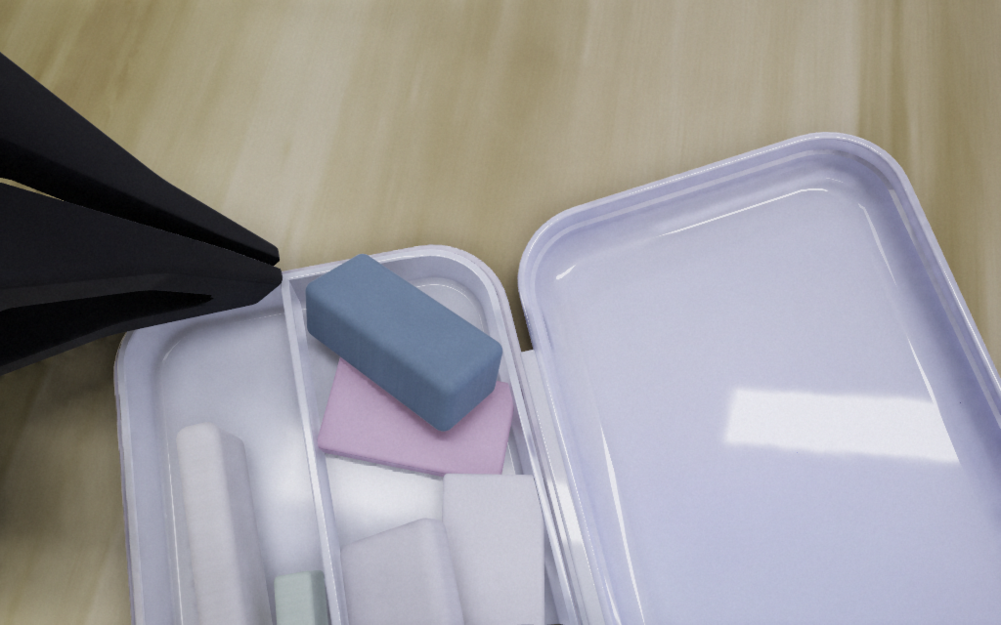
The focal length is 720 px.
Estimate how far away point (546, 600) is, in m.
0.163
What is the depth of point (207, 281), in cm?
14.8
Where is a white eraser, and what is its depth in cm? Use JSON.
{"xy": [232, 547], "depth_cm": 14.2}
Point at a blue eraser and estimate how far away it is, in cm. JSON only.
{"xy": [407, 329], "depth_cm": 15.5}
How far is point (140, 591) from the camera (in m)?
0.145
